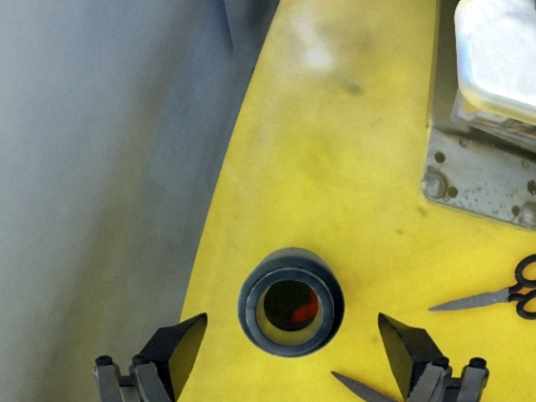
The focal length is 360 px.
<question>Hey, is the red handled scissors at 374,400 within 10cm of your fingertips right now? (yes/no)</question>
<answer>No.</answer>
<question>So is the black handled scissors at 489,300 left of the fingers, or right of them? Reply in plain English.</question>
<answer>Relative to the gripper, the black handled scissors at 489,300 is on the right.</answer>
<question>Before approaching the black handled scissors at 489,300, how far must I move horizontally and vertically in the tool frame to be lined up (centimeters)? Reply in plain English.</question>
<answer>To center the black handled scissors at 489,300 on the tool axis, the gripper moves 18.7cm right and 5.1cm down.</answer>
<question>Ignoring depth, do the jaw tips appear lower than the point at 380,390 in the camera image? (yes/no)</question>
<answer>No.</answer>
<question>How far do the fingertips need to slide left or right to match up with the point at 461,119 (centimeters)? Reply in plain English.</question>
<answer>The lateral move that lines the hand up with the point at 461,119 is 14.6cm right.</answer>
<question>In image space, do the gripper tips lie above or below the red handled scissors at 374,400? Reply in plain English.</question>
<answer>In the photo, the gripper tips are above the red handled scissors at 374,400.</answer>
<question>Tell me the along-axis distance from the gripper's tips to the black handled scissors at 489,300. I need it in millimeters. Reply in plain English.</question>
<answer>In the pointing direction, the distance still to close between the jaws and the black handled scissors at 489,300 is 116mm.</answer>
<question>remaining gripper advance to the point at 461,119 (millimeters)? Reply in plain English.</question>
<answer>Depth-wise, along the approach, the point at 461,119 lies in front of the fingers by 121mm.</answer>
